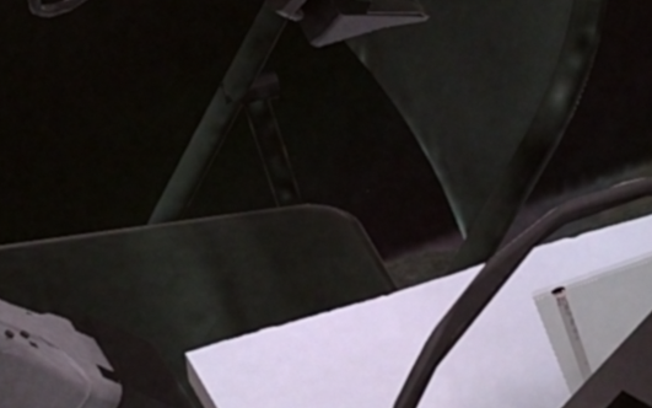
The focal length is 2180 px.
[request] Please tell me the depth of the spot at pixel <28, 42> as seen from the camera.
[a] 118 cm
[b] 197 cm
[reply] b
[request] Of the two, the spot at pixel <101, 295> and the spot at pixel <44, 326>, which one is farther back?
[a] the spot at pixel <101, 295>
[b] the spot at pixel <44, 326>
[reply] a
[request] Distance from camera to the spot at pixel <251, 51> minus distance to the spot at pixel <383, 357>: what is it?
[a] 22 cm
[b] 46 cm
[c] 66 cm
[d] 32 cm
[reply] b
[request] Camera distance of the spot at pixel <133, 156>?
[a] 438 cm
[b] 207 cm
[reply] b
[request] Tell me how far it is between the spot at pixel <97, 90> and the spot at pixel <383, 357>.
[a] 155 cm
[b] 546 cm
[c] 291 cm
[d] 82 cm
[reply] d
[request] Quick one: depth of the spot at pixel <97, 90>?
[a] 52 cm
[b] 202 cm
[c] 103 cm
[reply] b
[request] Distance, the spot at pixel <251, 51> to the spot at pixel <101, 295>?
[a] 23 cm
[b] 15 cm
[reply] a
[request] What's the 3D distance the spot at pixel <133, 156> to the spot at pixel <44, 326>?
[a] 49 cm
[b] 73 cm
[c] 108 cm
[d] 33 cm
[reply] c
